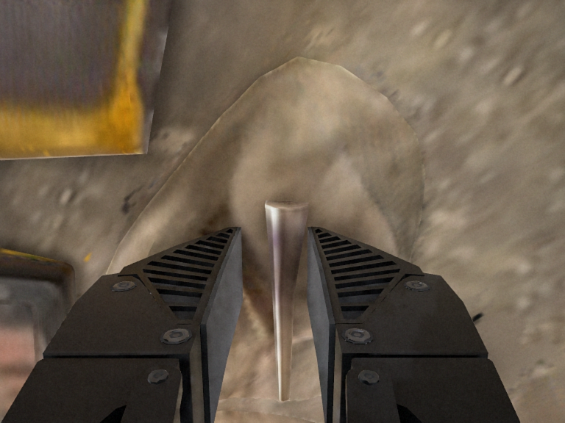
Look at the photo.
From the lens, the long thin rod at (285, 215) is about 129 mm away.
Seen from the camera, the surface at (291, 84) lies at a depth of 124 mm.
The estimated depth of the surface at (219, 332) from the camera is 94 mm.
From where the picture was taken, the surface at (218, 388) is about 93 mm away.
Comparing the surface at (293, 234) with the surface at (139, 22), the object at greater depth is the surface at (293, 234).
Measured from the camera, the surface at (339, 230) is 140 mm away.
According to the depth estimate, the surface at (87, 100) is 107 mm from the camera.
